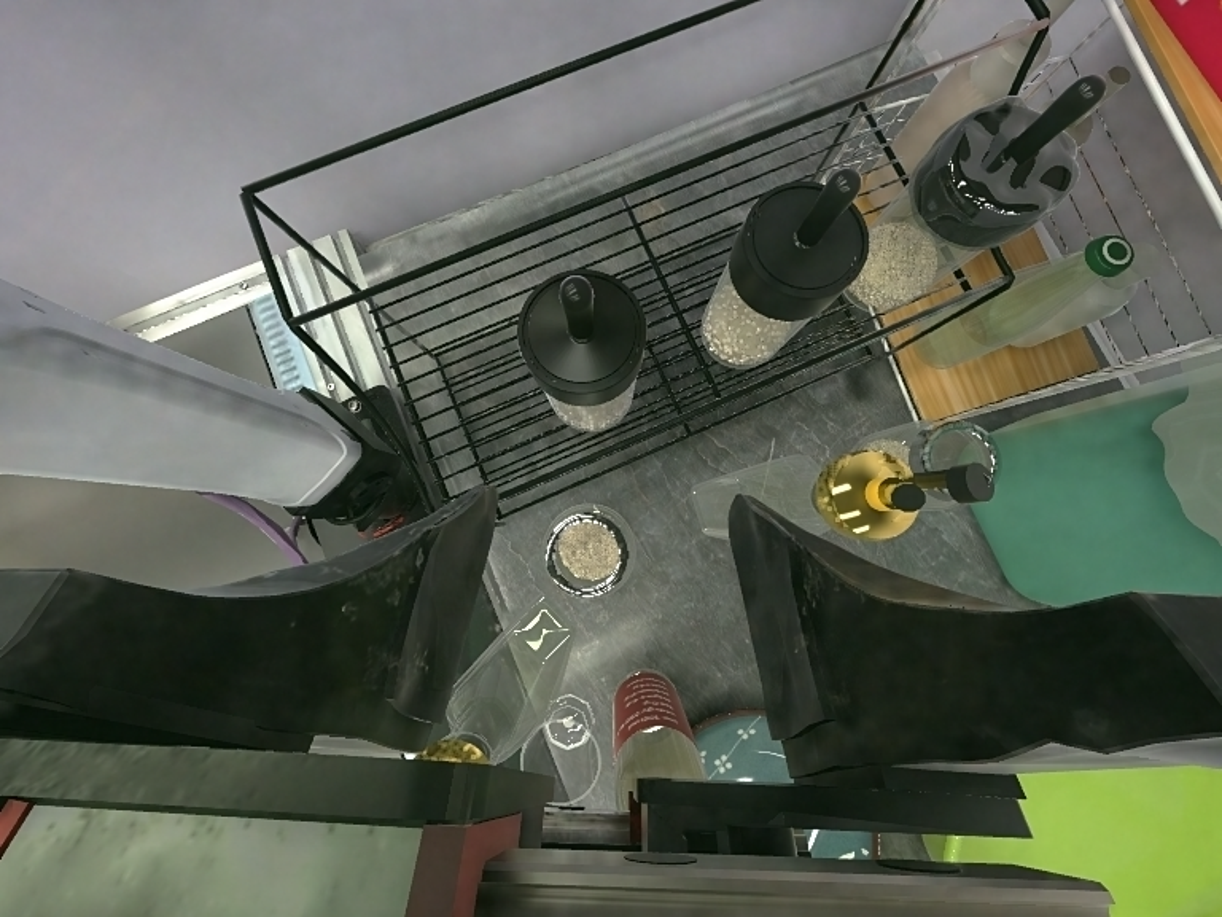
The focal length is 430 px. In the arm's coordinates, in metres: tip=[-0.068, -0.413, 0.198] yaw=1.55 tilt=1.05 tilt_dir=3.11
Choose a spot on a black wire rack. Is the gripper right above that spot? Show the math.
Black wire rack: at (452, 112)
Going straight down, the gripper lands at: (610, 502)
Offset right in the picture ~ -0.084 m
Offset up in the picture ~ 0.192 m
Picture right, in the arm's axes = (cos(yaw), sin(yaw)) = (cos(1.55), sin(1.55)) = (0.021, 1.000)
Picture up, in the arm's axes = (-sin(yaw), cos(yaw)) = (-1.000, 0.021)
Move = offset right * picture right + offset up * picture up = -0.084 * (0.021, 1.000) + 0.192 * (-1.000, 0.021) = (-0.194, -0.080) m
Goal = tip + move = (-0.068, -0.413) + (-0.194, -0.080) = (-0.262, -0.493) m
Distance to move = sqrt((-0.194)**2 + (-0.080)**2) = 0.210 m
Lined up (within 0.02 m)? 0.210 >= 0.02, so no
